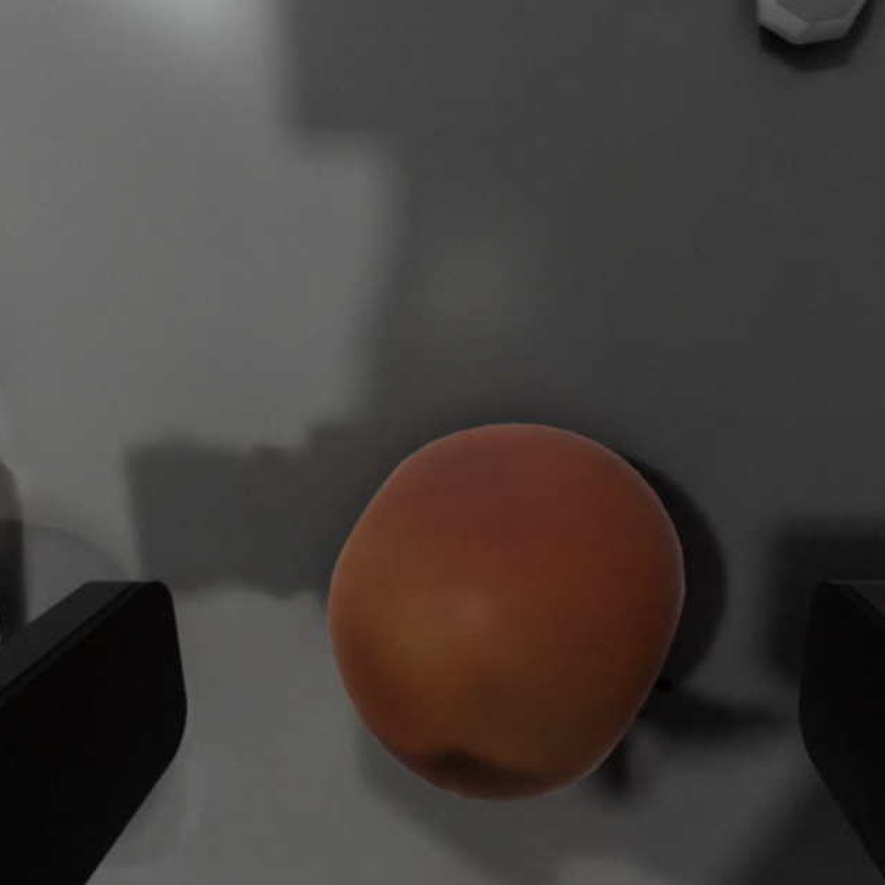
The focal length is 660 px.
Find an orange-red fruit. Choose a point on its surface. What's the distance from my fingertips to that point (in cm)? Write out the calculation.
Where the fingertips would meet: pixel (493, 648), depth ≈ 7.8 cm
Orange-red fruit: pixel (472, 623), depth ≈ 6.5 cm
Forward = object depth − fingertip depth = 6.5 − 7.8 = -1.3 cm
Right of the fingertips ≈ -0.2 cm
Down from the fingertips ≈ -0.6 cm
Straight-line distance = √(forward² + right² + down²) = √((-1.3)² + (-0.2)² + (-0.6)²) = 1.4 cm
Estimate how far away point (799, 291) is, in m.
0.101
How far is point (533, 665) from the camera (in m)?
0.064
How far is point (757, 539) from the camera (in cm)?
11.1
